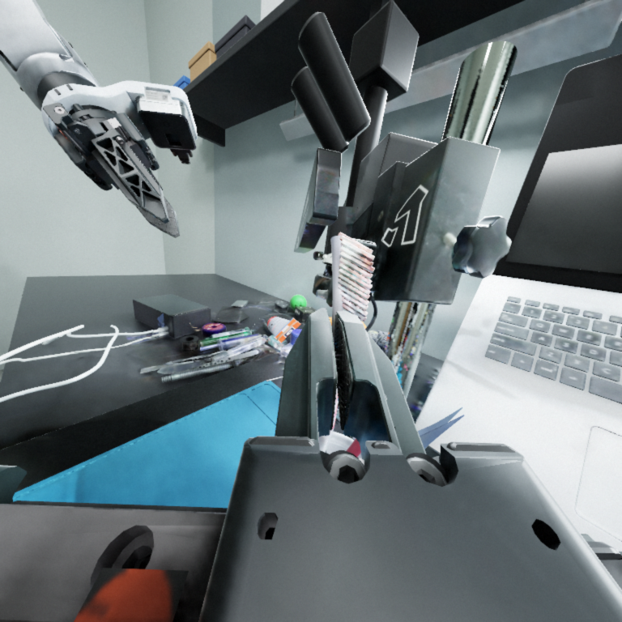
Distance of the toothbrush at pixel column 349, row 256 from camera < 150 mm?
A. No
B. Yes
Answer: B. Yes
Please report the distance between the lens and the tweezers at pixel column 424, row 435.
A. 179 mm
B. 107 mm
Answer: B. 107 mm
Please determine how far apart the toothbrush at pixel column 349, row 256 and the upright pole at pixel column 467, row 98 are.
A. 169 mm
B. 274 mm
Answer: A. 169 mm
